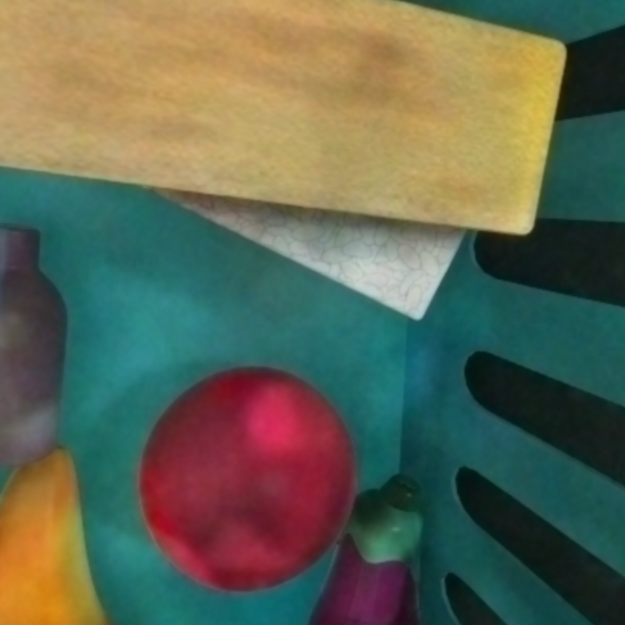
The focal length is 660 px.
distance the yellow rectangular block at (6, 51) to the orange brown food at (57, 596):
11.1 cm
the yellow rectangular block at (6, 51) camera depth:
7.1 cm
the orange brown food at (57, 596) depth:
13.9 cm
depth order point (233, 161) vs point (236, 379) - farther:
point (236, 379)
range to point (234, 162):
7.8 cm
